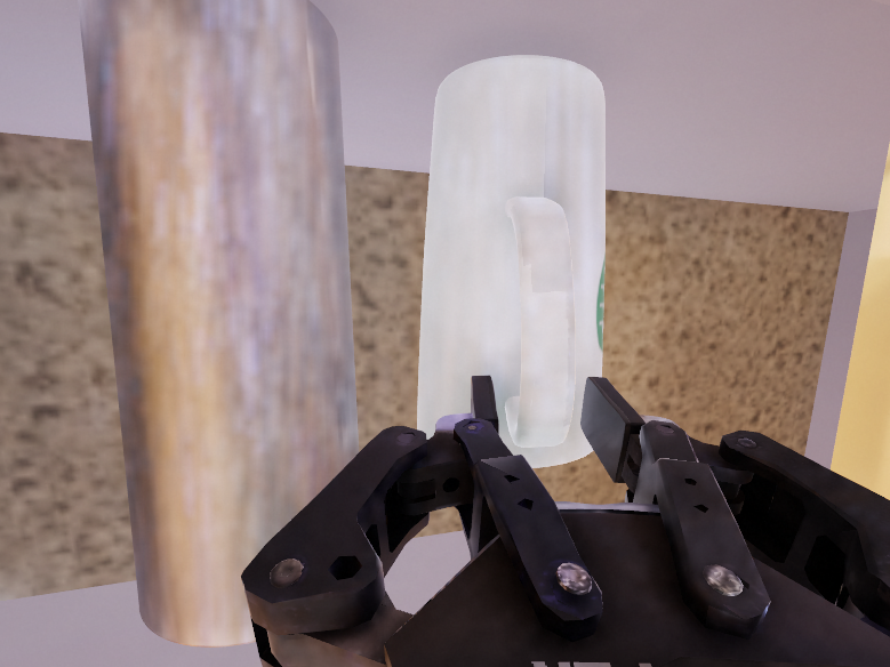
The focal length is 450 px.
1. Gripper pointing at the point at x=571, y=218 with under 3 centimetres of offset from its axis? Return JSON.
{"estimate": false}
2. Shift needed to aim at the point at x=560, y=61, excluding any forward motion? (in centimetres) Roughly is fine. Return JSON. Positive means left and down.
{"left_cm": -1, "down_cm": -11}
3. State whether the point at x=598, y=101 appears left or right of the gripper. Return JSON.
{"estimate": "right"}
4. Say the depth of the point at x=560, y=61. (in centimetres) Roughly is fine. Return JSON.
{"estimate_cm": 16}
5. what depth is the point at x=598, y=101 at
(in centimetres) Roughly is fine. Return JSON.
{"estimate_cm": 17}
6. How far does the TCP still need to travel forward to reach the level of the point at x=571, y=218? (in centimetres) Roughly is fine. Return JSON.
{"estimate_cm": 2}
